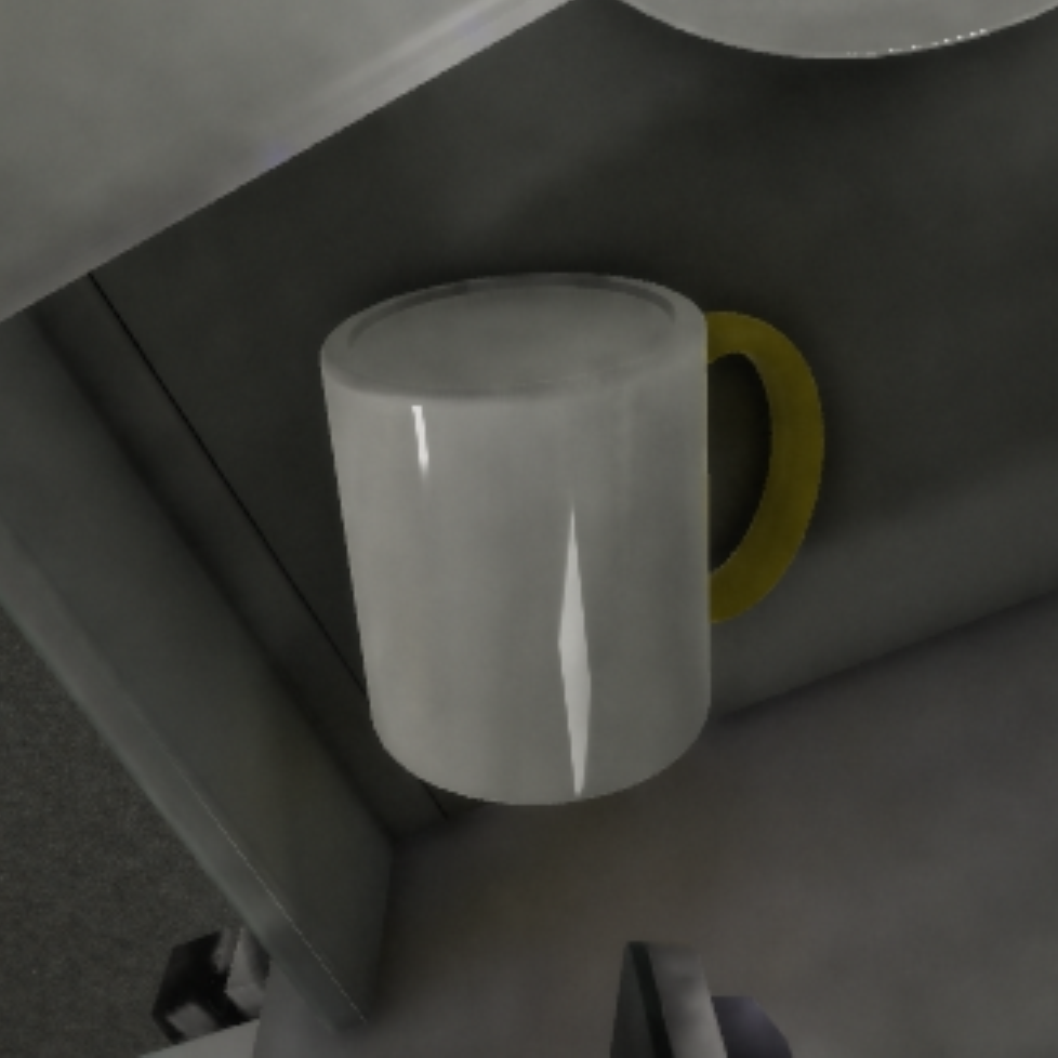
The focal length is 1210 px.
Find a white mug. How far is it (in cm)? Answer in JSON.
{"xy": [517, 634], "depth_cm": 24.4}
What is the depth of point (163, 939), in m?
1.365
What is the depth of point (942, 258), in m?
0.287
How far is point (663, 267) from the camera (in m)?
0.293
